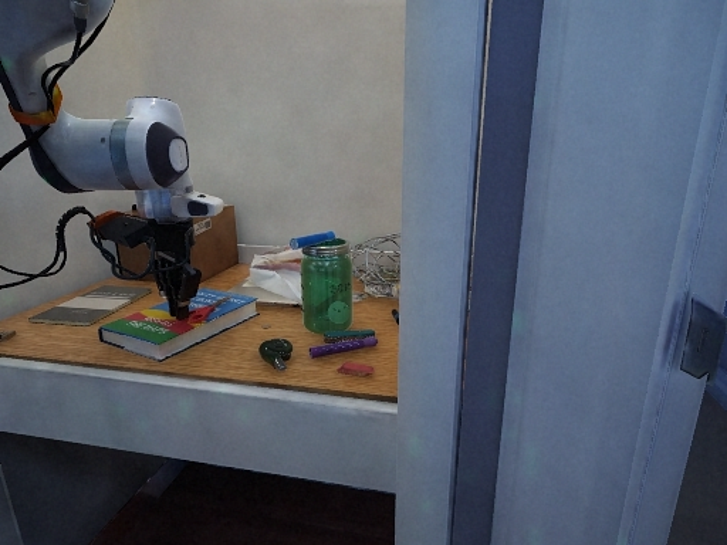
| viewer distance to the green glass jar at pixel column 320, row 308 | 0.789 m. |
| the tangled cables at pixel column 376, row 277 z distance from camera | 1.045 m. |
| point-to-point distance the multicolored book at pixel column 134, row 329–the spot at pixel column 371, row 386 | 0.422 m. |
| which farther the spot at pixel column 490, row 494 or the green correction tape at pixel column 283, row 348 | The green correction tape at pixel column 283, row 348. |
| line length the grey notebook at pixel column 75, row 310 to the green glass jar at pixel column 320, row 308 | 0.525 m. |
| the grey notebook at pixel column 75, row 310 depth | 0.910 m. |
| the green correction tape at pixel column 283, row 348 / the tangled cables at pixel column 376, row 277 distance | 0.379 m. |
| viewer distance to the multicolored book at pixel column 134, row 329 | 0.757 m. |
